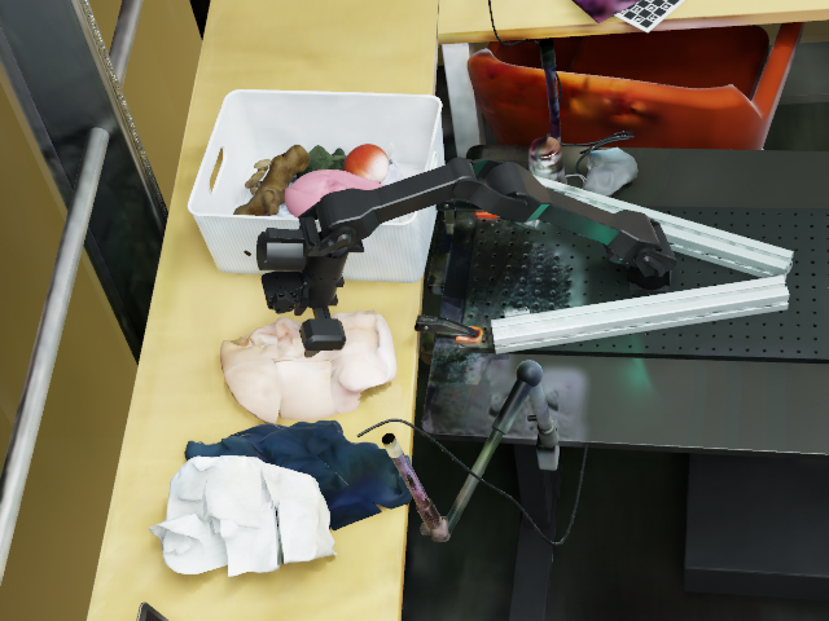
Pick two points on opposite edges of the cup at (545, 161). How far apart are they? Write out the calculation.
Actual size ≈ 5.7 cm
Opposite edges: (528, 165), (562, 159)
Size in pixels = √((562 − 528)² + (165 − 159)²) = 35 px
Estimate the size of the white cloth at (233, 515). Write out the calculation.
Actual size ≈ 23.6 cm
Opposite edges: (166, 519), (328, 511)
Size in pixels = √((328 − 166)² + (519 − 511)²) = 162 px
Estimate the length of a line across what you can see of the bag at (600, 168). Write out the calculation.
Actual size ≈ 7.9 cm
Opposite edges: (588, 156), (620, 188)
Size in pixels = √((620 − 588)² + (188 − 156)²) = 45 px
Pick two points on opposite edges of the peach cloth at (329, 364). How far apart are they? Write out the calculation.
Actual size ≈ 27.2 cm
Opposite edges: (224, 376), (394, 357)
Size in pixels = √((394 − 224)² + (376 − 357)²) = 171 px
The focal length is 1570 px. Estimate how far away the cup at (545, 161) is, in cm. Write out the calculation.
Depth = focal length × actual size / size in pixels = 1570 × 5.7 / 35 = 255.7 cm
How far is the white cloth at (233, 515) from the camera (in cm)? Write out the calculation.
Depth = focal length × actual size / size in pixels = 1570 × 23.6 / 162 = 228.7 cm
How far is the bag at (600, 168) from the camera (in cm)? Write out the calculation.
Depth = focal length × actual size / size in pixels = 1570 × 7.9 / 45 = 275.6 cm
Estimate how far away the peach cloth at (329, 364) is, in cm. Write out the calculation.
Depth = focal length × actual size / size in pixels = 1570 × 27.2 / 171 = 249.7 cm
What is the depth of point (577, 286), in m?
2.516
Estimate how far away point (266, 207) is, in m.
2.623
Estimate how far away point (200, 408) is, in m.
2.494
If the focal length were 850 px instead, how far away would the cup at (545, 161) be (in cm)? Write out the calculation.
Depth = focal length × actual size / size in pixels = 850 × 5.7 / 35 = 138.4 cm
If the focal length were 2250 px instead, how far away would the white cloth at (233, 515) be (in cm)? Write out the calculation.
Depth = focal length × actual size / size in pixels = 2250 × 23.6 / 162 = 327.8 cm
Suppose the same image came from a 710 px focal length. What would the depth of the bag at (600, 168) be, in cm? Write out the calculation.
Depth = focal length × actual size / size in pixels = 710 × 7.9 / 45 = 124.6 cm
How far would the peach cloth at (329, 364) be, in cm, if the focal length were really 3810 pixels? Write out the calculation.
Depth = focal length × actual size / size in pixels = 3810 × 27.2 / 171 = 606.0 cm
